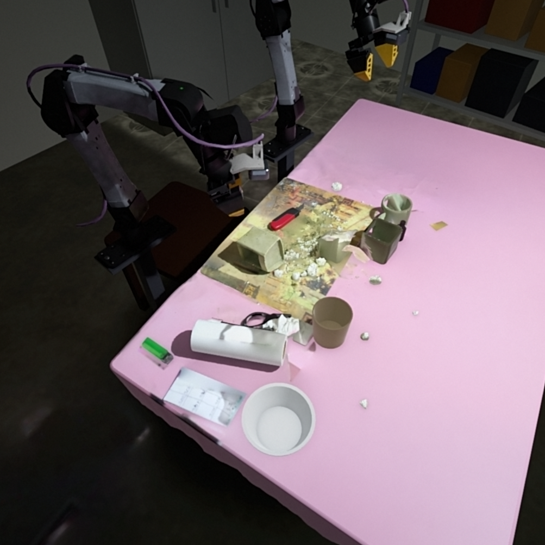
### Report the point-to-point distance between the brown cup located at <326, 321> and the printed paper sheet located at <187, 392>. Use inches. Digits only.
13.2

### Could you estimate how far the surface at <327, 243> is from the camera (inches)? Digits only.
39.9

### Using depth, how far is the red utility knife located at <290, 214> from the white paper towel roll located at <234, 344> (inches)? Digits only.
17.9

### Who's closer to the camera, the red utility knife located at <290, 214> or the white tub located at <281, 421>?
white tub

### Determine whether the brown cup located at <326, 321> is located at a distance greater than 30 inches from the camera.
yes

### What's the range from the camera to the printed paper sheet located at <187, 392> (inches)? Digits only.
33.2

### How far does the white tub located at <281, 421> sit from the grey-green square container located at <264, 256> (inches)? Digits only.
14.6

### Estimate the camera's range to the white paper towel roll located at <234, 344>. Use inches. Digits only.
33.3

